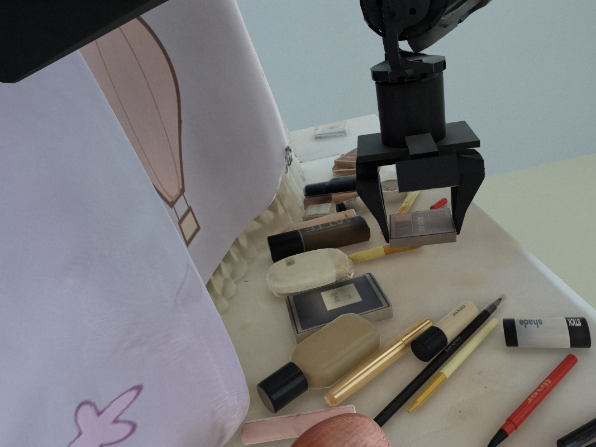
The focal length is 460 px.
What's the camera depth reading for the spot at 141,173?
approximately 25.2 cm
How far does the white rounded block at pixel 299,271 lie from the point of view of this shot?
approximately 48.8 cm
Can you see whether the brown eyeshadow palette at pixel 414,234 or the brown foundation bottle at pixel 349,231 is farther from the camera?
the brown foundation bottle
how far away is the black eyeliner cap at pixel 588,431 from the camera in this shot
approximately 28.5 cm
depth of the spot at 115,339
approximately 25.2 cm
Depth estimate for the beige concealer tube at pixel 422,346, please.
approximately 37.0 cm
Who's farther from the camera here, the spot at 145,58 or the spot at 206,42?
the spot at 206,42
